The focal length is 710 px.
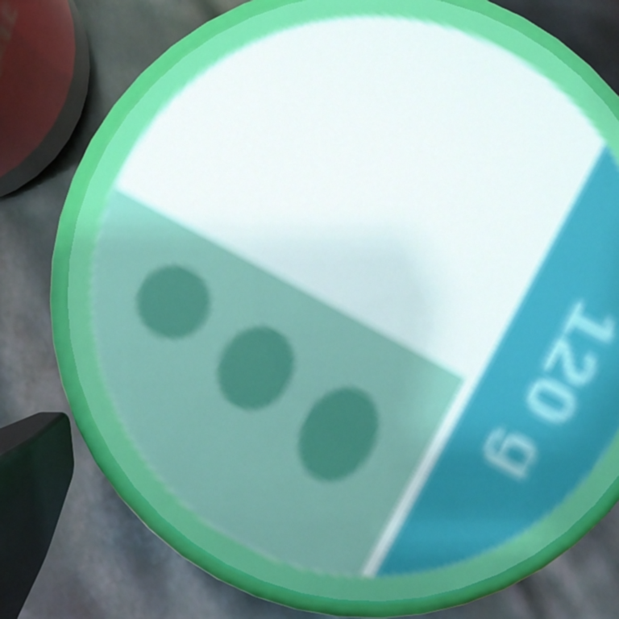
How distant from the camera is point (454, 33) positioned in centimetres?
9.8

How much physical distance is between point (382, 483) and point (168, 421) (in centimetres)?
3.0

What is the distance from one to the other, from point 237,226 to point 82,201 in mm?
21

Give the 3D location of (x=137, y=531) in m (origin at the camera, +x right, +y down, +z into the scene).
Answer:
(-0.034, 0.044, 0.142)

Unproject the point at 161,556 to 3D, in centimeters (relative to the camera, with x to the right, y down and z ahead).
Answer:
(-2.9, 4.9, 14.2)

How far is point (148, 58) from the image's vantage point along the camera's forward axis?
5.70 inches

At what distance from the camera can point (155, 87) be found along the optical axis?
0.320 feet

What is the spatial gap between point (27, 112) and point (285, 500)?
0.08m

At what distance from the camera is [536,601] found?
5.61 inches

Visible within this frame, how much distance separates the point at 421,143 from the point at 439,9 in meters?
0.02

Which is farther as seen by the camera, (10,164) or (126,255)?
(10,164)

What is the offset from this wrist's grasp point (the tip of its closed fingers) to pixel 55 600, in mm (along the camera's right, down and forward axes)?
(-57, 36, 31)

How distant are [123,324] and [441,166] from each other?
1.90 inches

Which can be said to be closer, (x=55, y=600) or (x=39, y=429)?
(x=39, y=429)

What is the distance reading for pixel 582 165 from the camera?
3.85 inches

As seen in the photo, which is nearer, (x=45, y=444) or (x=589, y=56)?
(x=45, y=444)

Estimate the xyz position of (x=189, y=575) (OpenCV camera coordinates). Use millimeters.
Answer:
(-24, 53, 142)

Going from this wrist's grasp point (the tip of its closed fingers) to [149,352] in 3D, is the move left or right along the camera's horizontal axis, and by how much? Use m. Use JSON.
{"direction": "left", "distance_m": 0.029}

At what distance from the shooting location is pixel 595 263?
0.10 meters

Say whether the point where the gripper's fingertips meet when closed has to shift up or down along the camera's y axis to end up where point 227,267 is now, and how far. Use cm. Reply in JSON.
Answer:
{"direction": "up", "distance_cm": 2.7}

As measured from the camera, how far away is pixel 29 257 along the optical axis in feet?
0.47

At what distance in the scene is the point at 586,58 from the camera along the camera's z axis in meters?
0.15

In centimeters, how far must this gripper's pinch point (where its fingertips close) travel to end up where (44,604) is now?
7.6

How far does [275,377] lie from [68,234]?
0.112ft

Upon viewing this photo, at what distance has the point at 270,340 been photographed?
0.317 ft
